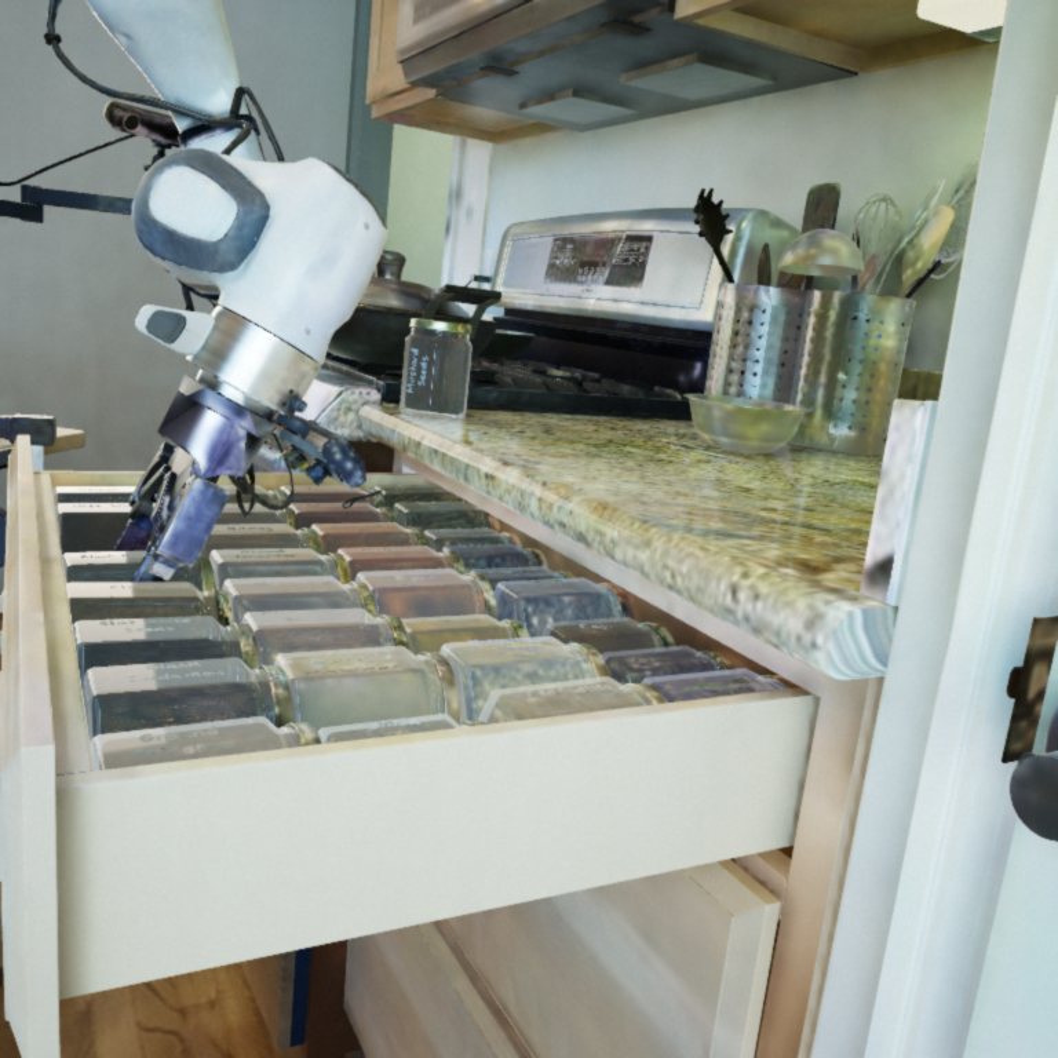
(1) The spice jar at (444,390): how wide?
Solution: 0.073 meters.
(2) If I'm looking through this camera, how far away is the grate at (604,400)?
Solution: 1.293 meters.
